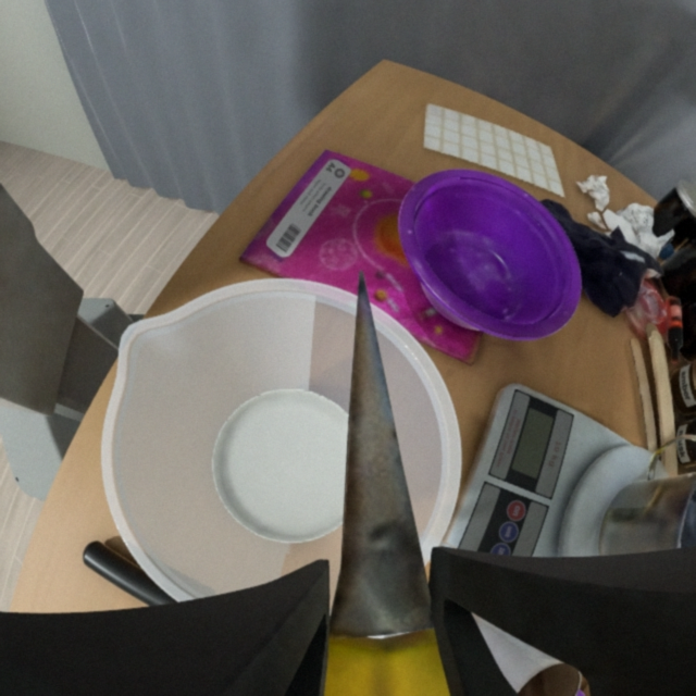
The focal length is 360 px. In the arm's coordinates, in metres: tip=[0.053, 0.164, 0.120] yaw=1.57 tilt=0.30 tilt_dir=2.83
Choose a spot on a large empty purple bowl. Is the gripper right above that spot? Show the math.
Large empty purple bowl: pixel (497, 255)
Where the gripper would land: (336, 515)
Error right in the picture: about 0.152 m
Error up in the picture: about 0.222 m
Picture right, in the arm's axes = (cos(yaw), sin(yaw)) = (cos(1.57), sin(1.57)) = (0.001, 1.000)
Picture up, in the arm's axes = (-sin(yaw), cos(yaw)) = (-1.000, 0.001)
Move = error right * picture right + error up * picture up = 0.152 * (0.001, 1.000) + 0.222 * (-1.000, 0.001) = (-0.222, 0.152) m
New position = tip + move = (0.053, 0.164) + (-0.222, 0.152) = (-0.169, 0.316) m
Length of the move = sqrt((-0.222)^2 + 0.152^2) = 0.269 m
Lined up (within 0.02 m)? 0.269 >= 0.02, so no
